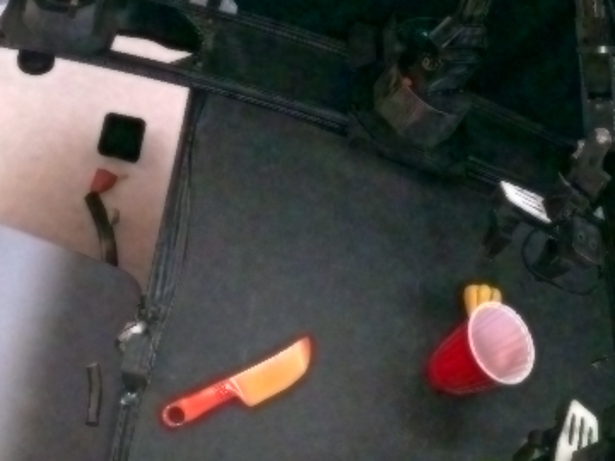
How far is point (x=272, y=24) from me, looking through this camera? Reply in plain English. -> It's about 97.4 centimeters away.
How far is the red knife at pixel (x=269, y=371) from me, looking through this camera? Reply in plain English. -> It's about 69.0 centimeters away.
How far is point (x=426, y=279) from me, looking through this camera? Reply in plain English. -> It's about 85.2 centimeters away.
